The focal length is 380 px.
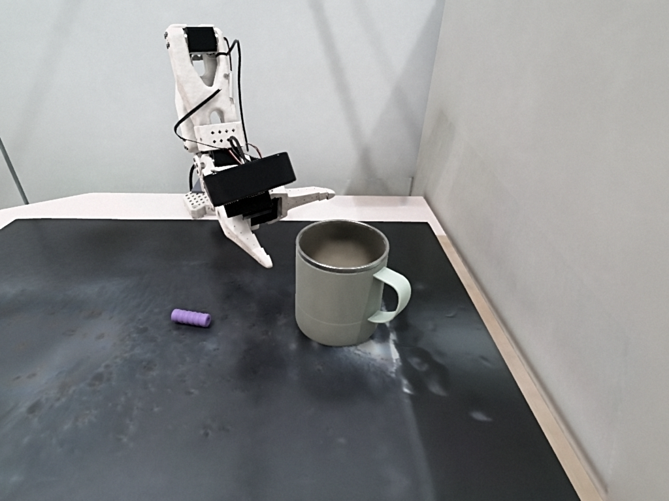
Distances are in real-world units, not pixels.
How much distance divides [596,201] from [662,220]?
0.054 m

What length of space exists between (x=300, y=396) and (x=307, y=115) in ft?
1.603

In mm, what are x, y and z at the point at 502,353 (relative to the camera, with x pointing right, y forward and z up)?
(166, 374, -102)

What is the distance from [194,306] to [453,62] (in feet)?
1.558

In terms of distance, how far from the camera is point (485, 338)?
389 mm

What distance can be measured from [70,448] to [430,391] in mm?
283

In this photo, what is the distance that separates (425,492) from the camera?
264 mm

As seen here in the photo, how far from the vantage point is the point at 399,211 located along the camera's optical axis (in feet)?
2.029

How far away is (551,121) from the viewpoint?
0.323m

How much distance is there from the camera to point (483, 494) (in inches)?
10.41

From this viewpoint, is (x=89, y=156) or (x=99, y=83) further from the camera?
(x=89, y=156)

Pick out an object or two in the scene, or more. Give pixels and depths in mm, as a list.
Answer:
- grey-green cup (345,259): 410 mm
- purple pen grip (197,317): 376 mm

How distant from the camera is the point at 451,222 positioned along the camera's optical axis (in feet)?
1.771

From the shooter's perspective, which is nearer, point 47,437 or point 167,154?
point 47,437

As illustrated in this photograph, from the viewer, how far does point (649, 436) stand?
9.04 inches

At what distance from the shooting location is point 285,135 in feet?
2.201

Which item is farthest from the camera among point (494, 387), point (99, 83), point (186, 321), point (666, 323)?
point (99, 83)

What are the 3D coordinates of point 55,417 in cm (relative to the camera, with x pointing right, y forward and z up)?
(-21.7, 29.5, -13.0)
